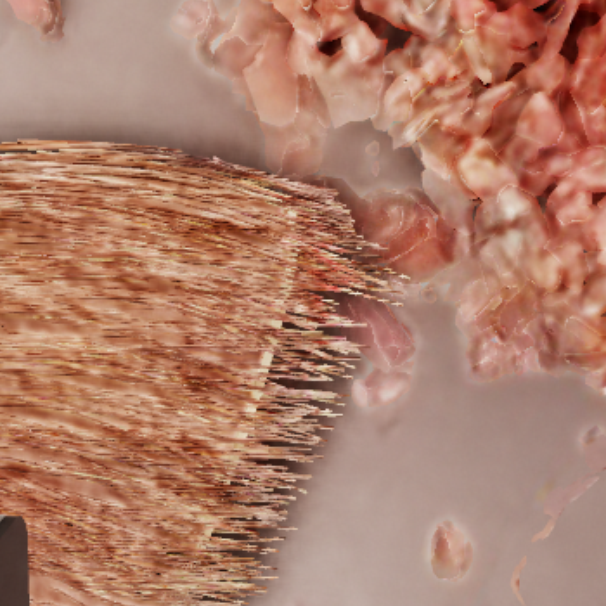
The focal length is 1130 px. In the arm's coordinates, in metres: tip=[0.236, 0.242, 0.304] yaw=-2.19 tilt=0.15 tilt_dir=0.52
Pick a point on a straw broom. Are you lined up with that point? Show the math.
Straw broom: at (18, 371)
Spot straight below the gripper: (451, 333)
Gap right in the image ≈ -0.133 m
Gap up in the image ≈ -0.018 m
Image right, in the arm's axes = (cos(yaw), sin(yaw)) = (cos(-2.19), sin(-2.19)) = (-0.580, -0.814)
Image up, in the arm's axes = (-sin(yaw), cos(yaw)) = (0.814, -0.580)
Move = gap right · image right + gap up · image up = -0.133 · (-0.580, -0.814) + (-0.018) · (0.814, -0.580) = (0.062, 0.119) m
Goal = tip + move = (0.236, 0.242) + (0.062, 0.119) = (0.298, 0.361) m
Length of the move = √(0.062² + 0.119²) = 0.134 m
Lined up (within 0.02 m)? 0.134 ≥ 0.02, so no
